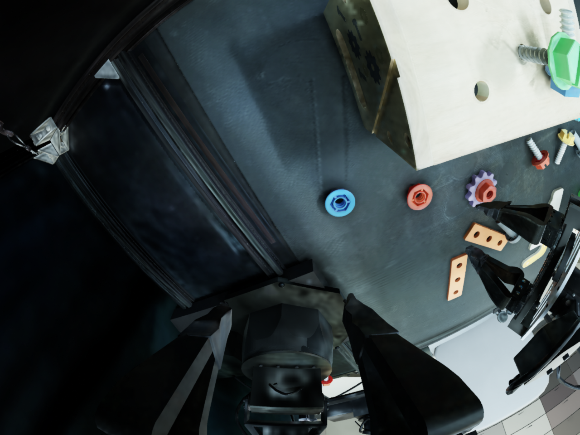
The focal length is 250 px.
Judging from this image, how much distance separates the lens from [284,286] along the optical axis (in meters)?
0.305

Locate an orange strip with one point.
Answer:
(480, 234)

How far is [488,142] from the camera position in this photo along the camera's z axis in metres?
0.123

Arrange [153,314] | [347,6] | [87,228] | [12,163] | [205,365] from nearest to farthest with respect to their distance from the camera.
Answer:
[205,365]
[347,6]
[12,163]
[87,228]
[153,314]

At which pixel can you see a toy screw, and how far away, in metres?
[525, 53], 0.084 metres

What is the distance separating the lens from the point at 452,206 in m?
0.294

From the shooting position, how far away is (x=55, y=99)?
0.186m

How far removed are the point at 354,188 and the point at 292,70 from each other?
145 mm

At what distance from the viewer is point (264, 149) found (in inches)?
10.18

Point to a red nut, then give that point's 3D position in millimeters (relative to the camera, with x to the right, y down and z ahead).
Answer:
(416, 205), at (153, -14, 279)

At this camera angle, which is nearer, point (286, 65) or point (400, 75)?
point (400, 75)

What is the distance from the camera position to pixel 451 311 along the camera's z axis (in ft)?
1.379

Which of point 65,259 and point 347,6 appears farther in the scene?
point 65,259

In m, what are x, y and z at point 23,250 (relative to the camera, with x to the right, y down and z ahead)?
(-0.285, 0.035, 0.161)

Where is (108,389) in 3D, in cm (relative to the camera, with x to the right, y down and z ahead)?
(-21.3, 20.1, 19.4)

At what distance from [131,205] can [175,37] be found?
21.6cm

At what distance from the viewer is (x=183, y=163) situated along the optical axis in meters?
0.246

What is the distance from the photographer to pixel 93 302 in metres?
0.226

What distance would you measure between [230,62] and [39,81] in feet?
0.650

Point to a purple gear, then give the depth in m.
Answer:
[478, 178], 0.261 m

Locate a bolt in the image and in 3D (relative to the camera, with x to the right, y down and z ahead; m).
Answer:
(541,157), at (0.358, -0.086, 0.226)

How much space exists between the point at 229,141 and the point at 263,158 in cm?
4.1

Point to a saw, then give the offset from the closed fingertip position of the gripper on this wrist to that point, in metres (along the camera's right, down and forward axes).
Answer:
(539, 251), offset (0.518, 0.028, 0.217)
